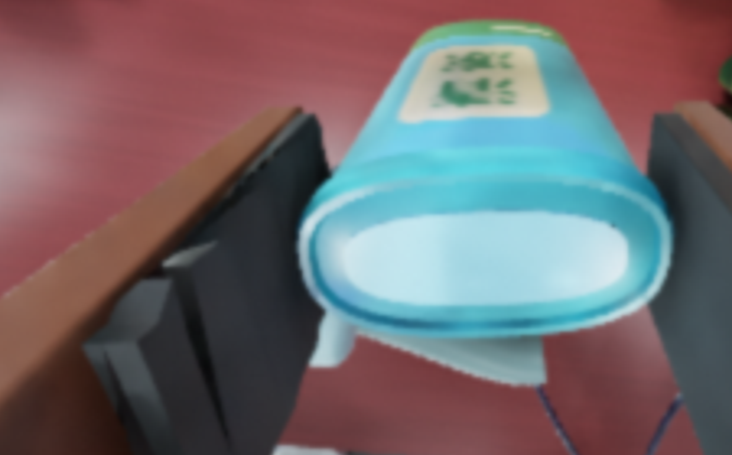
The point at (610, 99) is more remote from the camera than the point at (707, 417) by 6.8 inches.
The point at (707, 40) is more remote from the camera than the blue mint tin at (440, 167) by 5.5 inches.
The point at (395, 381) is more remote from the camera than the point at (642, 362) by 2.0 inches.
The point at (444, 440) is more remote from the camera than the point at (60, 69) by 4.2 inches.
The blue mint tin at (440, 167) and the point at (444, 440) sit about 14.8 inches from each other.
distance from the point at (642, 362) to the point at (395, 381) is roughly 6.4 inches
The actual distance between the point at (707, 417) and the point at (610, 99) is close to 8.3 inches.
